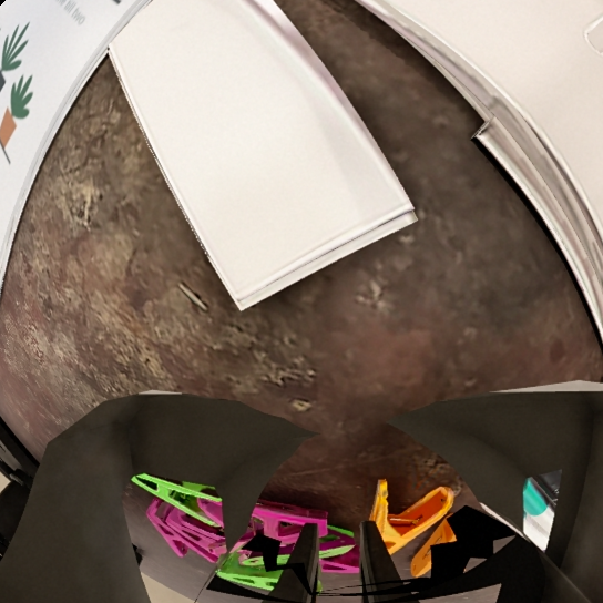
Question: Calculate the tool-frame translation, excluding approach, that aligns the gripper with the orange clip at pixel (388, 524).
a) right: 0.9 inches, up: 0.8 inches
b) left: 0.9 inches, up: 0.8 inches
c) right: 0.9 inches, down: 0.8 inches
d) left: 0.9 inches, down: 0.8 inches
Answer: c) right: 0.9 inches, down: 0.8 inches

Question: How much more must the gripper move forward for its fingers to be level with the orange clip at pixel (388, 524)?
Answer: 0.5 inches

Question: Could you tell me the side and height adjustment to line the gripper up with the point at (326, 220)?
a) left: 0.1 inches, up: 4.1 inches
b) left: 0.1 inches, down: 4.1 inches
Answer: a) left: 0.1 inches, up: 4.1 inches

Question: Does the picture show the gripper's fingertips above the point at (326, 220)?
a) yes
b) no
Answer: b) no

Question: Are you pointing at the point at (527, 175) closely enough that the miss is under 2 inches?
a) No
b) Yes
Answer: a) No

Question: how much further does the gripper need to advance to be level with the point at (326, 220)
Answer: 0.5 inches

